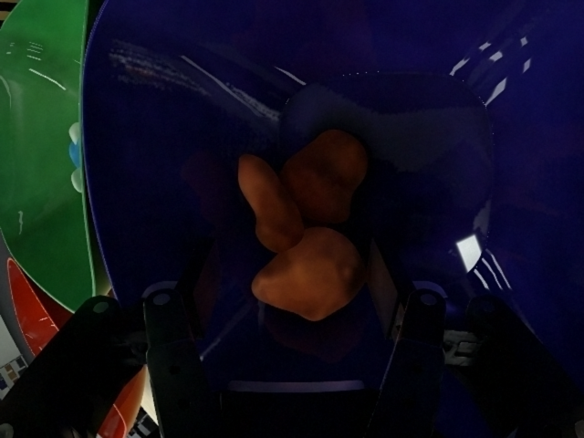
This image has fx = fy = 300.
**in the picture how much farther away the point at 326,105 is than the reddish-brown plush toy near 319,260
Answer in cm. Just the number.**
2.1

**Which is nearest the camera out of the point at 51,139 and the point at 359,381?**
point at 359,381

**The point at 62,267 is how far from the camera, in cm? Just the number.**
17.3

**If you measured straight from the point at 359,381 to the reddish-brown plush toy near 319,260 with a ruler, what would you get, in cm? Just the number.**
5.9

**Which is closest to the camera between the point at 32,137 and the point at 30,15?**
point at 30,15

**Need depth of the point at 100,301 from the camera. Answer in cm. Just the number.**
7.5

